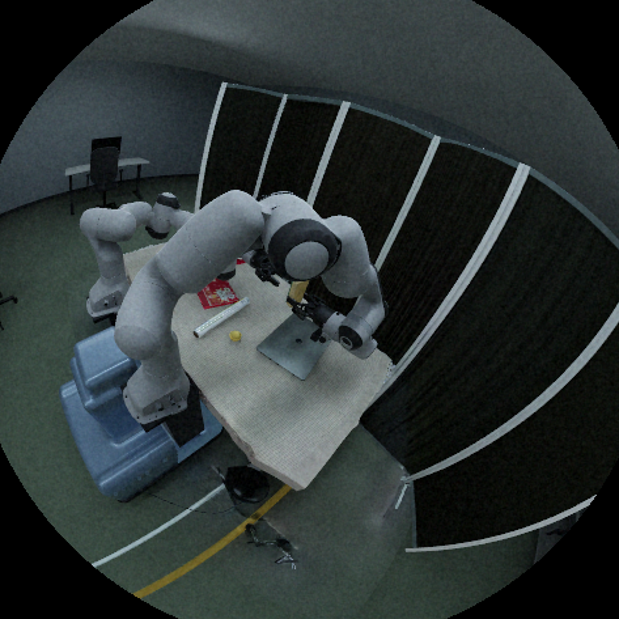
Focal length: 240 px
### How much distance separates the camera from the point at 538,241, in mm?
537

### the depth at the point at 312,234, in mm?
315

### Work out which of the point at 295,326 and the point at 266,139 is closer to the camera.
point at 295,326

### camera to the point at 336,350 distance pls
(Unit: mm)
985

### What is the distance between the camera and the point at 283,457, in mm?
578

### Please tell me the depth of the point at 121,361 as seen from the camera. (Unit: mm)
574

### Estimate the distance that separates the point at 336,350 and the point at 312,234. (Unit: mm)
733

